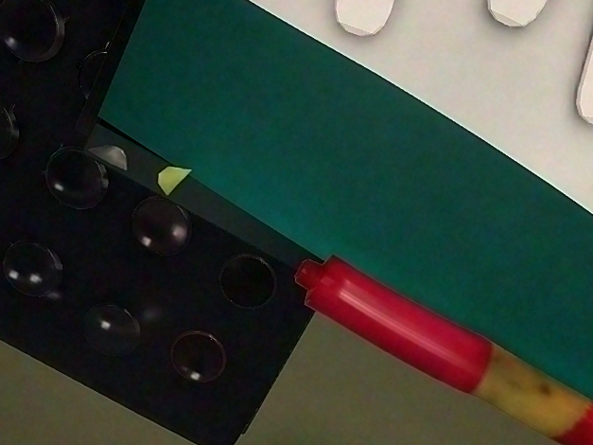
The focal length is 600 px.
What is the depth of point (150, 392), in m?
0.477
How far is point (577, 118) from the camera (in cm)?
23.1
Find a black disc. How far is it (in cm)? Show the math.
Pixel: (24, 13)
Opposite edges: (4, 45), (53, 4)
Size in pixels = sqrt((53 - 4)^2 + (45 - 4)^2) = 64 px
Real size: about 4.5 cm
Distance from the camera = focal length * real size / size in pixels = 600 * 4.5 / 64 = 42.2 cm
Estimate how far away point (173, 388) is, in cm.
47.4
